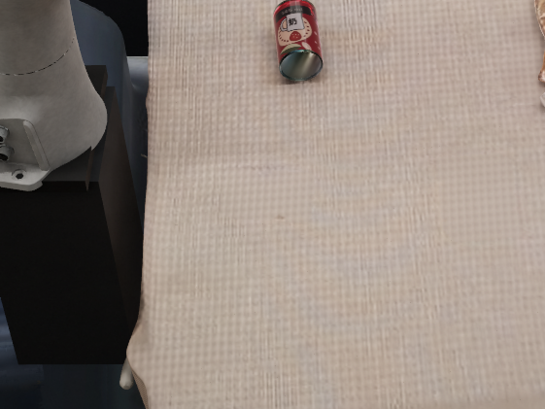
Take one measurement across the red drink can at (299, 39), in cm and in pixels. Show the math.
Real size ≈ 4.9 cm
Edges: (276, 42), (319, 37)
Size in pixels = √((319 - 276)² + (42 - 37)²) = 43 px
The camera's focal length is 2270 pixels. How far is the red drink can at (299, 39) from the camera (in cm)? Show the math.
Distance from the camera = focal length × real size / size in pixels = 2270 × 4.9 / 43 = 258.7 cm
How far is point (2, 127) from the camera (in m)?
2.408
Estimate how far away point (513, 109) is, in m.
2.527
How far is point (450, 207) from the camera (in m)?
2.425
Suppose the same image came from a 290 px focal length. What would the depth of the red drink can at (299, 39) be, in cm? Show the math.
Distance from the camera = focal length × real size / size in pixels = 290 × 4.9 / 43 = 33.0 cm
